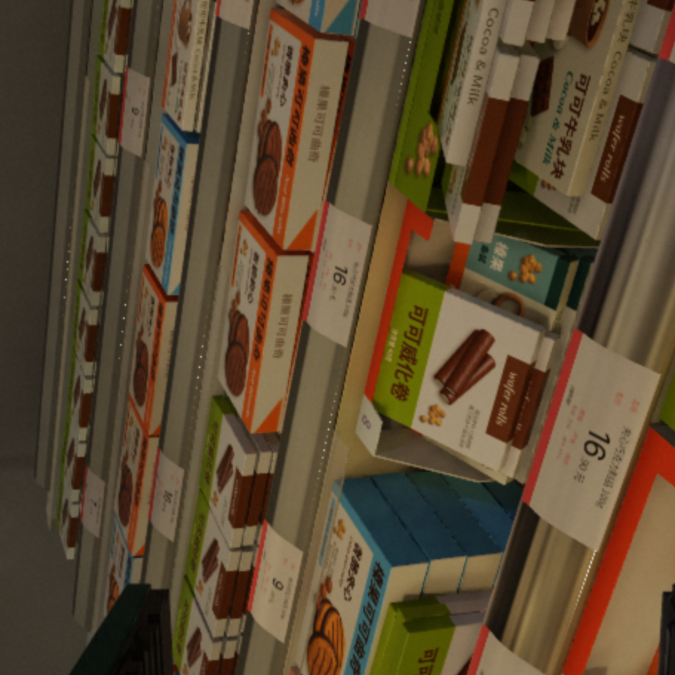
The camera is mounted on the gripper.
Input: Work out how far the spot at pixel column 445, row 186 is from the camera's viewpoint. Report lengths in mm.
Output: 638
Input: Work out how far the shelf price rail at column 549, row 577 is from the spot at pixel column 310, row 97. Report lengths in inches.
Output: 17.2
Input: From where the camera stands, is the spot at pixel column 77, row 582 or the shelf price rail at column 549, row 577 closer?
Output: shelf price rail at column 549, row 577
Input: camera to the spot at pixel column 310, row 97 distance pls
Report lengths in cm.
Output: 80.0
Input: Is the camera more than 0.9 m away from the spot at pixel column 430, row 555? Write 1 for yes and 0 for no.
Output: 0
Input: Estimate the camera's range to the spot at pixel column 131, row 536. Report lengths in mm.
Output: 1287
